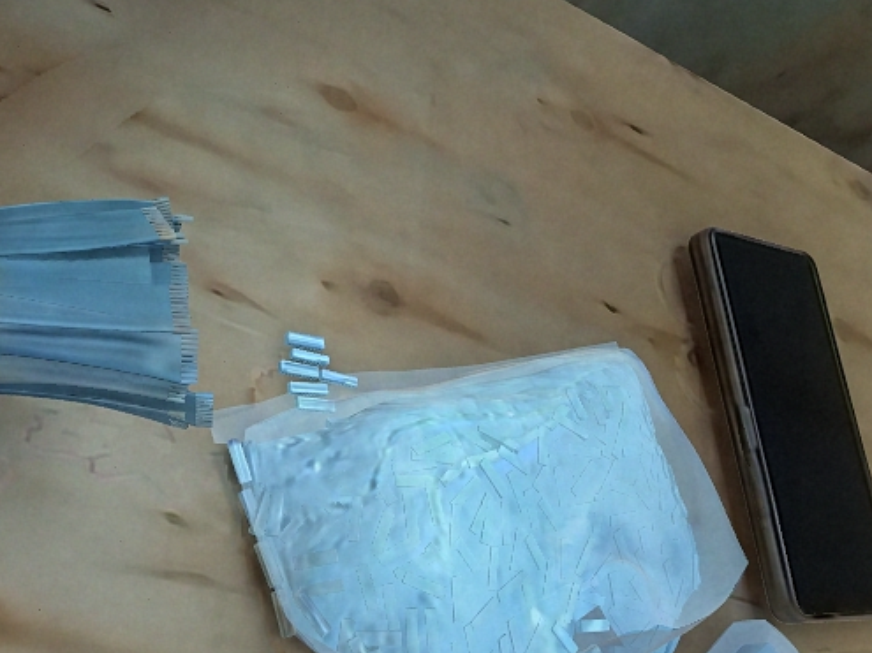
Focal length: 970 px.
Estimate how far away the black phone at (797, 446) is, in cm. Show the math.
Actual size: about 16.7 cm
Edges: (744, 234), (841, 621)
Size in pixels = sqrt((841 - 744)^2 + (621 - 234)^2) = 399 px
Distance from the camera = focal length * actual size / size in pixels = 970 * 16.7 / 399 = 40.6 cm
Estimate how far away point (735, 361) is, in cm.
39.6
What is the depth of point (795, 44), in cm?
64.4
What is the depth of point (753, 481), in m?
0.383
